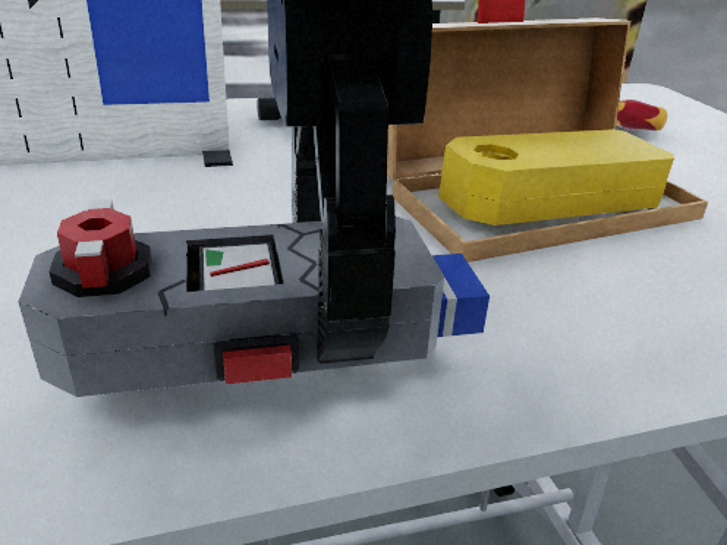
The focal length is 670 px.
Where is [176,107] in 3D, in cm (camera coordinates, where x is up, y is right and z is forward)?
(14.7, -16.7, 60.0)

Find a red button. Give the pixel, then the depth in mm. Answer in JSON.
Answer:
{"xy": [279, 359], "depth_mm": 302}

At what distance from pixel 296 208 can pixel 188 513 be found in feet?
0.528

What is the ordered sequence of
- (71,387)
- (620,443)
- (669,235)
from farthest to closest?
(669,235)
(620,443)
(71,387)

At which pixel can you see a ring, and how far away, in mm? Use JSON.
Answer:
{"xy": [101, 238], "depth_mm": 290}

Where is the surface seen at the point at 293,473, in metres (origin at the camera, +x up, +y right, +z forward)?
(-0.092, -0.032, 0.304)

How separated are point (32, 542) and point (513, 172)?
37.0 cm

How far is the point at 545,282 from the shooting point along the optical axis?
0.460 meters

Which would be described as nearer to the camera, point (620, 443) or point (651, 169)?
point (620, 443)

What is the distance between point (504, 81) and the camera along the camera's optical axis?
61.6 centimetres

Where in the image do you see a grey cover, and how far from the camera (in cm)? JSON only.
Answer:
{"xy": [166, 314], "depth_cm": 28.9}

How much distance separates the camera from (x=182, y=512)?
284mm

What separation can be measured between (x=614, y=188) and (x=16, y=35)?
1.618 feet

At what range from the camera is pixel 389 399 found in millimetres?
350

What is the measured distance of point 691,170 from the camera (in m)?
0.655

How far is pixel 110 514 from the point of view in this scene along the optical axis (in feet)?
0.922

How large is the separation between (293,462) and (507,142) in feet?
1.086

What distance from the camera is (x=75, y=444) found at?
0.314m

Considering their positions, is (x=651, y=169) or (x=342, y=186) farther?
(x=651, y=169)

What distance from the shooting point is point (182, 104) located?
60.0 centimetres
